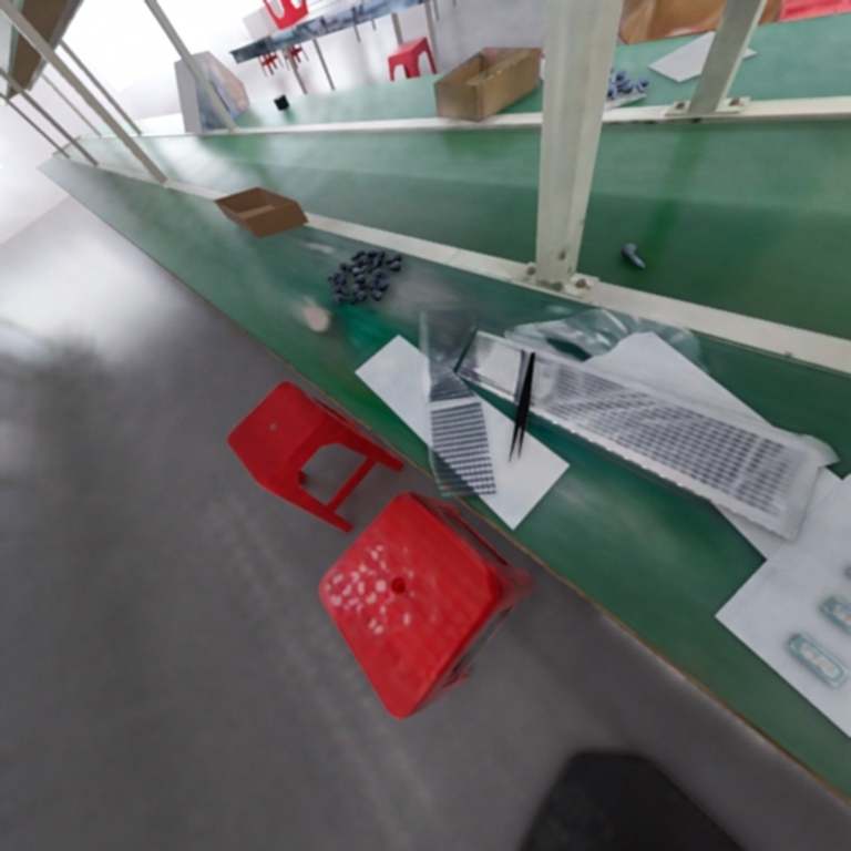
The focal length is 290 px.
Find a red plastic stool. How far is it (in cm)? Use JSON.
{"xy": [412, 553], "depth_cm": 55.2}
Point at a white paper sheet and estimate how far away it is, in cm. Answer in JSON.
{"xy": [798, 566], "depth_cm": 21.5}
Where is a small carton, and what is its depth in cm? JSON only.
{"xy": [498, 84], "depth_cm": 66.4}
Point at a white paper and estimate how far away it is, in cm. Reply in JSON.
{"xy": [650, 357], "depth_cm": 31.9}
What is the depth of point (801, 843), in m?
0.587
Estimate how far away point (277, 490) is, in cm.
83.4
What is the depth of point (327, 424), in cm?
85.3
